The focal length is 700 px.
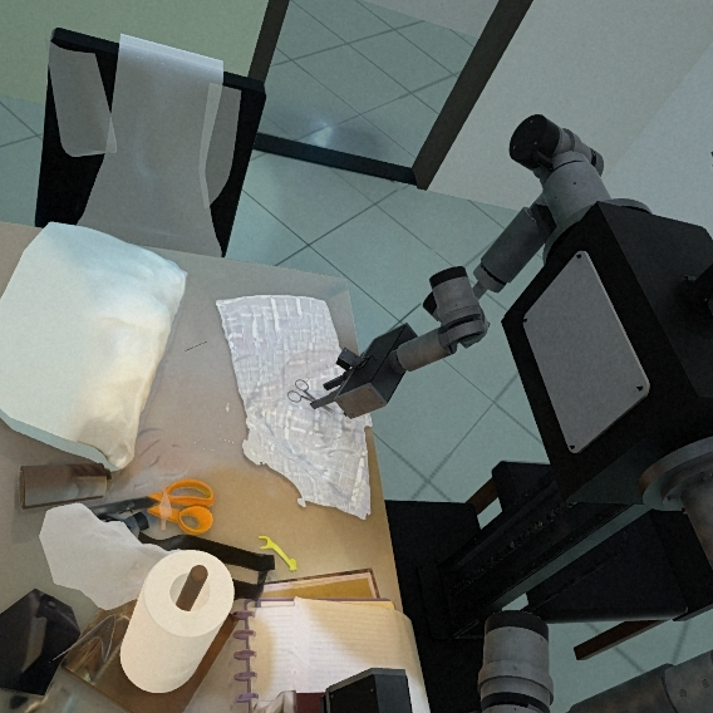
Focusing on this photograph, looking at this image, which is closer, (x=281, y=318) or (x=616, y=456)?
(x=616, y=456)

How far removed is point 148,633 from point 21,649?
0.21 metres

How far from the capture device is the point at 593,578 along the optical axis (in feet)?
5.27

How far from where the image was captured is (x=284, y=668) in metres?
0.91

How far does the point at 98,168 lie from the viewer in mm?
1398

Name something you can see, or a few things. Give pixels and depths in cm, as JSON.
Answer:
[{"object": "white fabric panel", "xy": [320, 473], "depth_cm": 111.6}, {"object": "paper towel roll", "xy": [155, 650], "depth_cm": 73.3}, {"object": "white pillow", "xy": [67, 342], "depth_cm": 100.6}, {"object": "orange-handled scissors", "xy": [201, 505], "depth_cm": 100.5}]

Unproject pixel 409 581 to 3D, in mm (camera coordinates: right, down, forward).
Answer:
(121, 511, 1585)

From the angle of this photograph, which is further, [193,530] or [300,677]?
[193,530]

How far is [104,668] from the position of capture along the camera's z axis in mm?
829

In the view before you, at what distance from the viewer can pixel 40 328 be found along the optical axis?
1018mm

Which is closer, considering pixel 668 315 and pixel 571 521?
pixel 668 315

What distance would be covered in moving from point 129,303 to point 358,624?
0.58 metres

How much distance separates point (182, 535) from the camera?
38.39 inches

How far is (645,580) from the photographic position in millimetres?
1659

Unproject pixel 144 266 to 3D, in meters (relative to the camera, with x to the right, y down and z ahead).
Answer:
(-0.344, -0.146, 1.141)

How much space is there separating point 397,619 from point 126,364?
53.5cm

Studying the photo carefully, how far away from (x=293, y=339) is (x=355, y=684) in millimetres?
706

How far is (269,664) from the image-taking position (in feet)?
2.96
